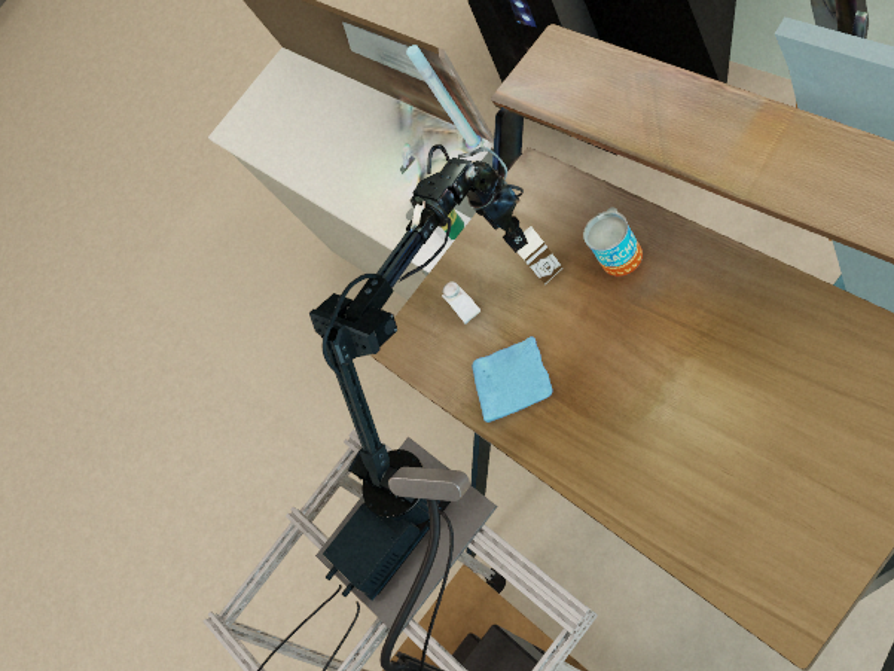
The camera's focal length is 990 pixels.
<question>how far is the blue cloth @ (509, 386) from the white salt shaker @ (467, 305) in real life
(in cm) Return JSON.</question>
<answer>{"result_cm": 16}</answer>
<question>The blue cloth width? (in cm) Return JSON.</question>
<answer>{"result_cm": 11}</answer>
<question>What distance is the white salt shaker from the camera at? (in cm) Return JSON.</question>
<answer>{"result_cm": 157}</answer>
